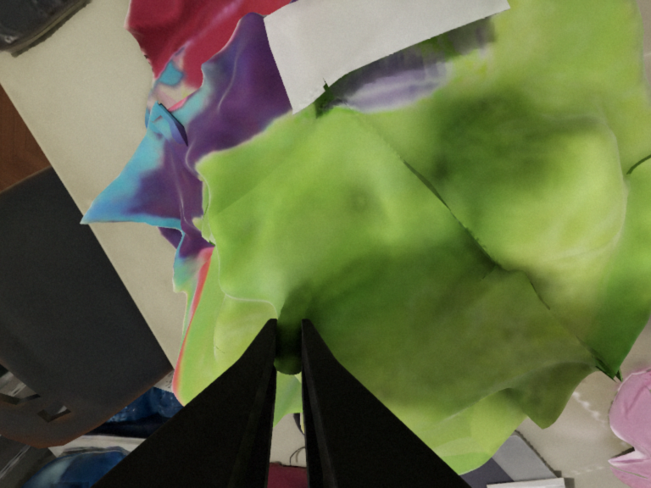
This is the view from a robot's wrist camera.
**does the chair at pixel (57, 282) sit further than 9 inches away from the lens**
Yes.

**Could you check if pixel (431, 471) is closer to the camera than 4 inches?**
Yes.

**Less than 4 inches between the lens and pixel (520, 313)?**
No.

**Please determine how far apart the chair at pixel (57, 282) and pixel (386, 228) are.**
22.3 inches.

